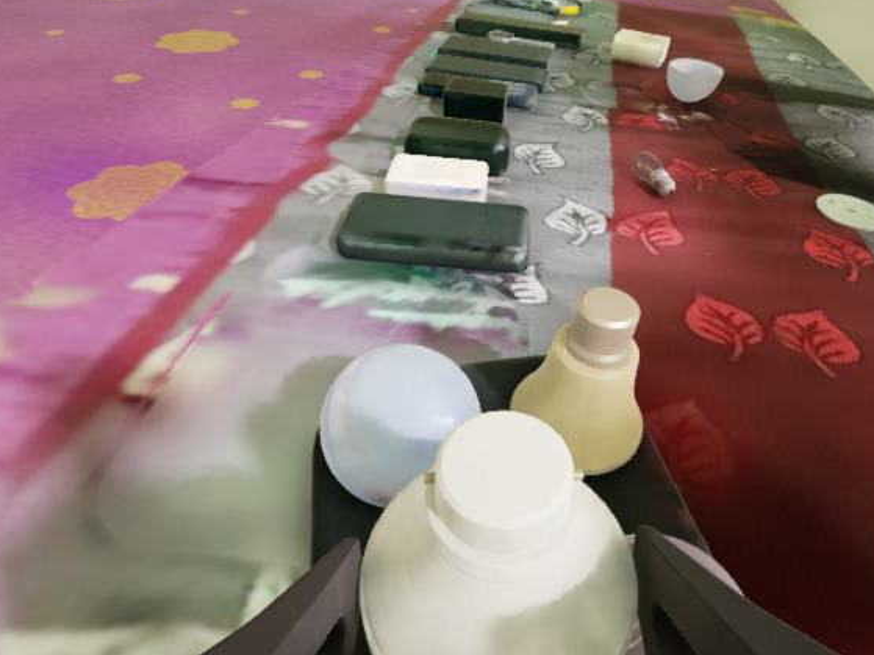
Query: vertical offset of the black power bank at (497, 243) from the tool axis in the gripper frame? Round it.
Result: It's 2 centimeters up.
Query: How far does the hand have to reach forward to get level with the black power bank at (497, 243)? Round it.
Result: About 25 centimeters along the axis.
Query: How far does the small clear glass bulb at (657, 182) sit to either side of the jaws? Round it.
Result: Around 14 centimeters to the right.
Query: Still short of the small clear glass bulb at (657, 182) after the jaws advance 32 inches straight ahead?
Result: No.
